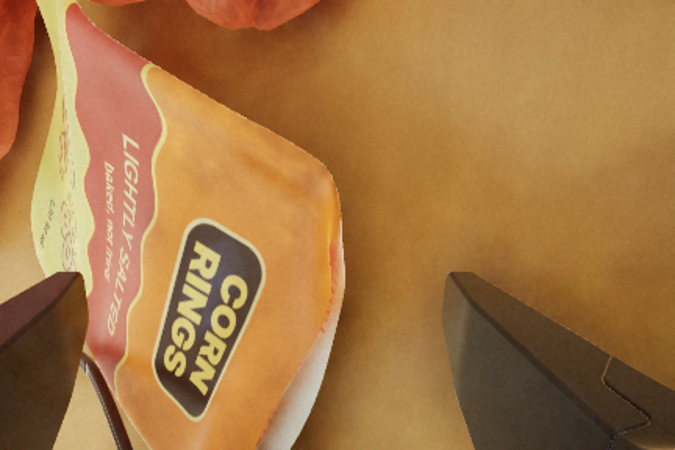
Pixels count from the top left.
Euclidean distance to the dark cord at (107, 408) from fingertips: 8.2 centimeters
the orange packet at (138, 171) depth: 16.3 centimeters
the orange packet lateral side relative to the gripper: left
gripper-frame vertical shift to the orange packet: 0.5 centimeters up
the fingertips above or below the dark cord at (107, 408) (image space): above
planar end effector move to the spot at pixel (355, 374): 2.0 centimeters right / 3.4 centimeters down
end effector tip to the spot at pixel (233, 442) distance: 5.8 centimeters
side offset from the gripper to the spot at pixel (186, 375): 2.1 centimeters left
